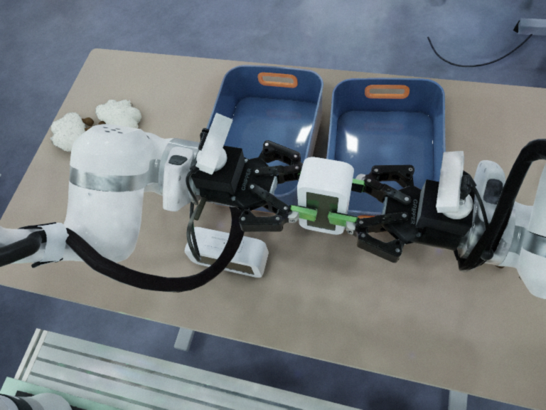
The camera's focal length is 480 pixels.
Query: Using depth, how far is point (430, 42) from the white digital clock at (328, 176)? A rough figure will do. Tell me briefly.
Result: Straight line: 181cm.
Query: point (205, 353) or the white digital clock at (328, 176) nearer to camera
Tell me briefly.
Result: Should be the white digital clock at (328, 176).
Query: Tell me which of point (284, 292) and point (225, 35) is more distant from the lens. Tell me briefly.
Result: Point (225, 35).
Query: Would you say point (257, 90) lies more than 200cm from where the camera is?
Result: no
